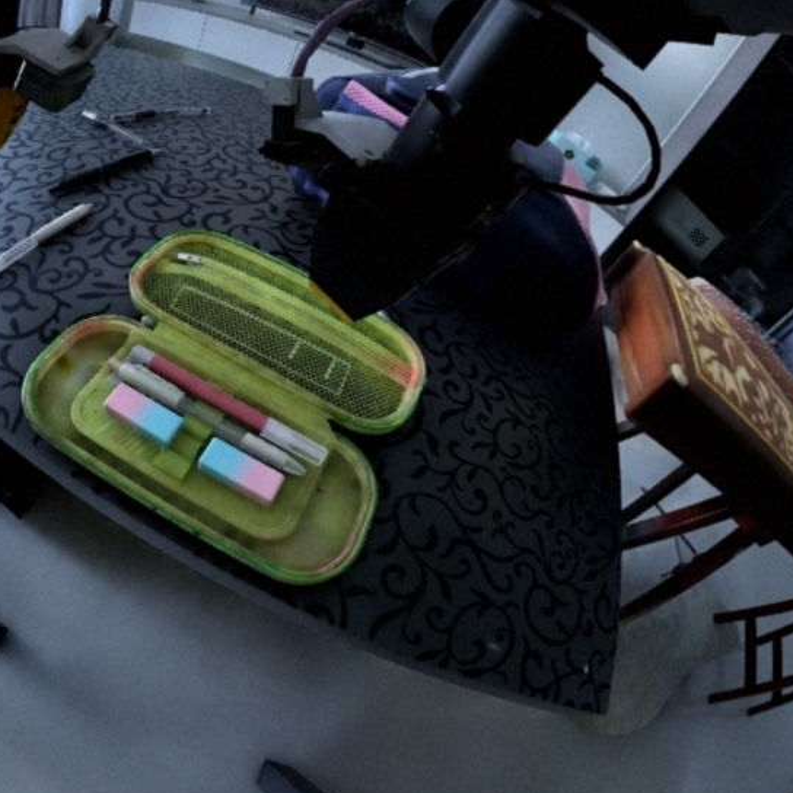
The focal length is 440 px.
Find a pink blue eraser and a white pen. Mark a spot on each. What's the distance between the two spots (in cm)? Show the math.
Pink blue eraser: pixel (255, 475), depth ≈ 24.4 cm
White pen: pixel (159, 385), depth ≈ 25.1 cm
Offset in the image plane ≈ 8.1 cm
Depth offset = 25.1 − 24.4 = 0.7 cm
Distance = √(offset in the image plane² + depth offset²) = √(8.1² + 0.7²) = 8.1 cm
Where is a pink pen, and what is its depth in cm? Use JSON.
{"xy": [277, 435], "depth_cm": 26.2}
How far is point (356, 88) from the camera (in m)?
0.332
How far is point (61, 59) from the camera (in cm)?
16.6
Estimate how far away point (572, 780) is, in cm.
59.3
